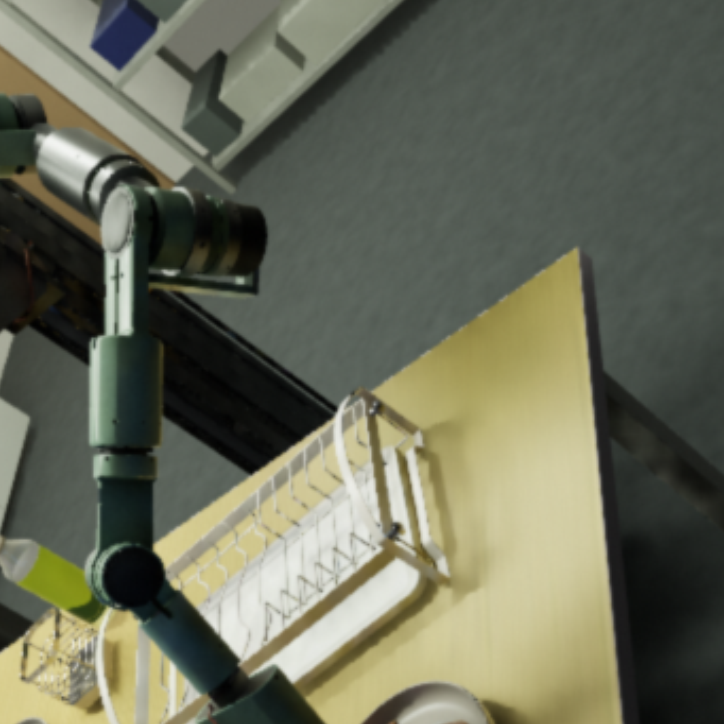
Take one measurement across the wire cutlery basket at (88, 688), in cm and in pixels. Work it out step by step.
Actual span ≈ 10.7 cm
Edges: (47, 693), (85, 624)
Span in pixels = sqrt((85 - 47)^2 + (693 - 624)^2) = 79 px
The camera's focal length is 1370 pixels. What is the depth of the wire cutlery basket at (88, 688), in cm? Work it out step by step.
Distance = focal length * actual span / span in pixels = 1370 * 10.7 / 79 = 185.6 cm
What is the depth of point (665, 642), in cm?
215.5
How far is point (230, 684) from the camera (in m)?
1.18
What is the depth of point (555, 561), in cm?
128.8
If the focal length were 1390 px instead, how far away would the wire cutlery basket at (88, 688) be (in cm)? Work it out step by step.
Distance = focal length * actual span / span in pixels = 1390 * 10.7 / 79 = 188.3 cm
